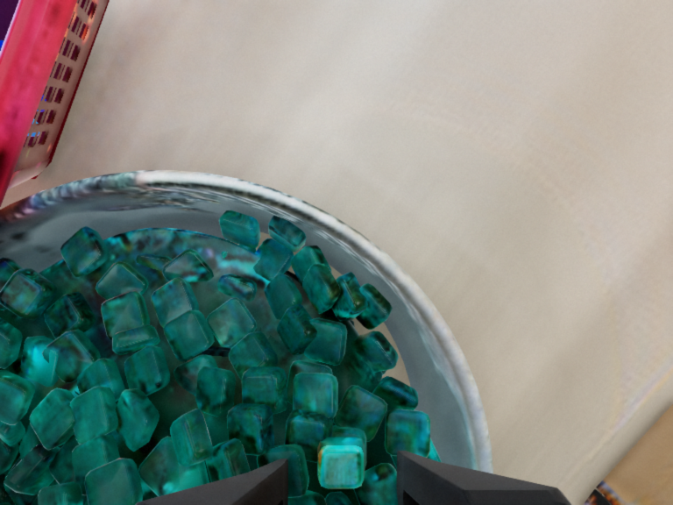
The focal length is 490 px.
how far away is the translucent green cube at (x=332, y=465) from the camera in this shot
16.1 cm
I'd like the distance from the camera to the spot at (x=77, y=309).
18.5 cm
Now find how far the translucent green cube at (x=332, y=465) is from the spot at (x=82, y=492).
8.3 cm
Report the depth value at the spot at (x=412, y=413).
17.6 cm
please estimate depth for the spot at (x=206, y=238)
20.3 cm
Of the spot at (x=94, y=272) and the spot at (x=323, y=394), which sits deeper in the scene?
The spot at (x=94, y=272)
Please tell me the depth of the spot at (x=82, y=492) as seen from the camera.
16.0 cm
